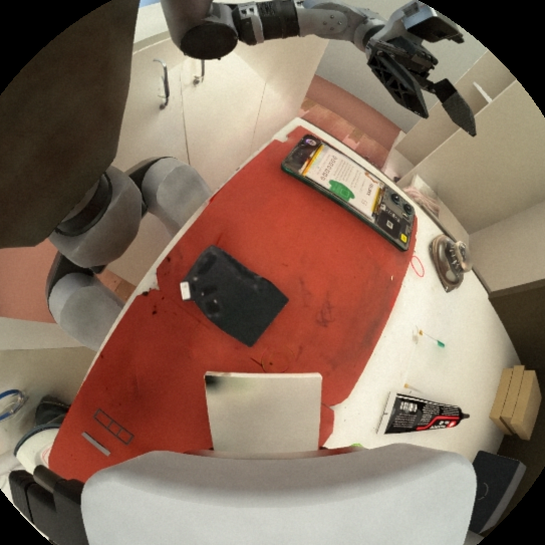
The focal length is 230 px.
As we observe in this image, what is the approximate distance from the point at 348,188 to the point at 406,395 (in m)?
0.23

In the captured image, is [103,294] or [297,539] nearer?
[297,539]

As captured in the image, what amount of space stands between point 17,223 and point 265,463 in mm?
199

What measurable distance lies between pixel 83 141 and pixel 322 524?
0.20 metres

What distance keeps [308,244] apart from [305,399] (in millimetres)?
133

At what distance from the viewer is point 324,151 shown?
230 millimetres

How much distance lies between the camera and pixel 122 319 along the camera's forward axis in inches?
5.88

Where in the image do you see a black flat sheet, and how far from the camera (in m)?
[237, 304], 0.170 m

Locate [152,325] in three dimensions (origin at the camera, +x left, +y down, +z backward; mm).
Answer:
(93, 40, -154)

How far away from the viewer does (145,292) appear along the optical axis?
0.16 metres

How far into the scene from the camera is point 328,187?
0.21 meters

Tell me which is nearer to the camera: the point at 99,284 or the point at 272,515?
the point at 272,515

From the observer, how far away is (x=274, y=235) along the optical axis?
0.641 feet

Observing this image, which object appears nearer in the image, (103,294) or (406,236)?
(406,236)

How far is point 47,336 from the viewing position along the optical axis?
43.4 cm

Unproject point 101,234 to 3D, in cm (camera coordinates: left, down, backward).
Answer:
(20.3, -5.1, -21.7)

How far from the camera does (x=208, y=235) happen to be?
0.599 feet

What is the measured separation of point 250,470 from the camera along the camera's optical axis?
0.060 feet
